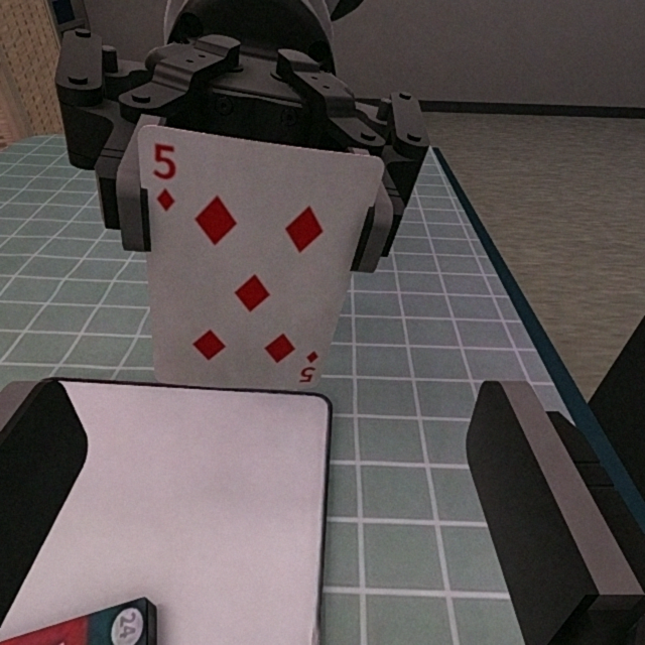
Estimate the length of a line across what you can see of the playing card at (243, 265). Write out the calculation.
Real span ≈ 5.5 cm
Edges: (146, 252), (349, 281)
Span in pixels = √((349 - 146)² + (281 - 252)²) = 205 px
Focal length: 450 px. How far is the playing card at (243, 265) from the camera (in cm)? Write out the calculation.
Depth = focal length · real span / span in pixels = 450 · 5.5 / 205 = 12.1 cm
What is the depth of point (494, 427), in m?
0.08
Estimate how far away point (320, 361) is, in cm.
15.1
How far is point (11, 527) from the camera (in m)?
0.07
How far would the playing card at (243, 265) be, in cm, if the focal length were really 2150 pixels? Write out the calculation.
Depth = focal length · real span / span in pixels = 2150 · 5.5 / 205 = 57.7 cm
